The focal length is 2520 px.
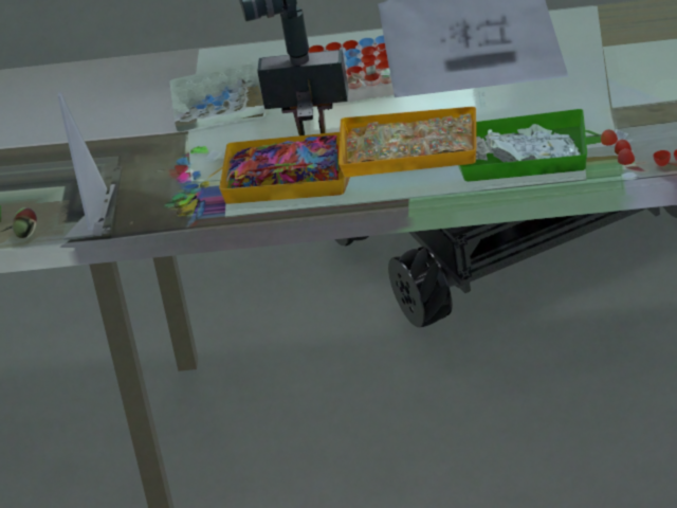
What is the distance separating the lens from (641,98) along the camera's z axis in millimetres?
4552

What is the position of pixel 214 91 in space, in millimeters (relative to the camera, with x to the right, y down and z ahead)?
(-234, -306, 4753)

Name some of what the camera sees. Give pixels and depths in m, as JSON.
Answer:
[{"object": "green tray", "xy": [548, 165], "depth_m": 4.384}, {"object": "yellow candy tray", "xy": [345, 123], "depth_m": 4.500}, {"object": "white plastic rack", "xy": [204, 108], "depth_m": 4.700}]

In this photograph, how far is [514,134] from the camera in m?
4.474

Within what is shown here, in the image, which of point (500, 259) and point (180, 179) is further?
point (500, 259)

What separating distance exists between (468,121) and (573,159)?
0.678ft

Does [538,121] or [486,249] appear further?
[486,249]

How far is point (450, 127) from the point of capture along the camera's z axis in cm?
445.1

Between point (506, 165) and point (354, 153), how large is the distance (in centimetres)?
26.9

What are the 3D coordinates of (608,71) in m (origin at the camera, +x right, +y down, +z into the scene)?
(0.497, -0.336, 4.641)

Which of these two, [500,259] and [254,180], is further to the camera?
[500,259]

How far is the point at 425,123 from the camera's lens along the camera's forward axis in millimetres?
4464

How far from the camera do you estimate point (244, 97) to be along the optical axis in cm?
468.9

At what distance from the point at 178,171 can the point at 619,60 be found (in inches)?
33.16

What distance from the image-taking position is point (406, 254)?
5.225 m

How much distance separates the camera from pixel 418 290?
203.71 inches

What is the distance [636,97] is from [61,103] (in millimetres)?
1048

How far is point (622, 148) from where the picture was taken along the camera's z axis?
14.480 ft
